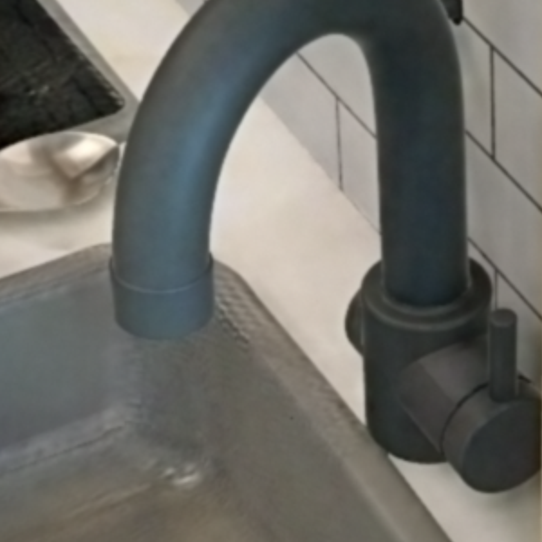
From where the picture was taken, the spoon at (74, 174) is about 91.2 cm away.
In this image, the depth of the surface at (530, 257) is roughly 78.4 cm.
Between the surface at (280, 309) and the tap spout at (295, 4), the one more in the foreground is the tap spout at (295, 4).
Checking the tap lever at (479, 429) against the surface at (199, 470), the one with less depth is the tap lever at (479, 429).
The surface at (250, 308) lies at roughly 85.0 cm from the camera.
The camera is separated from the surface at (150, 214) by 67.2 cm.
